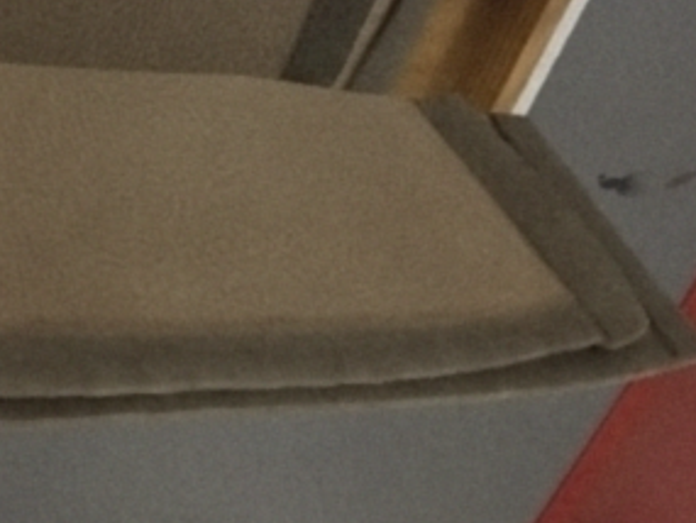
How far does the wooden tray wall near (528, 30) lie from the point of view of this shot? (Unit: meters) 0.442 meters.
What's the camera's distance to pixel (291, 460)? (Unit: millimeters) 2040 millimeters.
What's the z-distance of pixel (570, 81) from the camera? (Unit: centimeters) 183.8 centimeters.
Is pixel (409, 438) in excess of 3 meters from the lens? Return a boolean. False
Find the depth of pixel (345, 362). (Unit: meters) 0.285 meters.
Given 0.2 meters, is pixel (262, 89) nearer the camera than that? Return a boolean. False
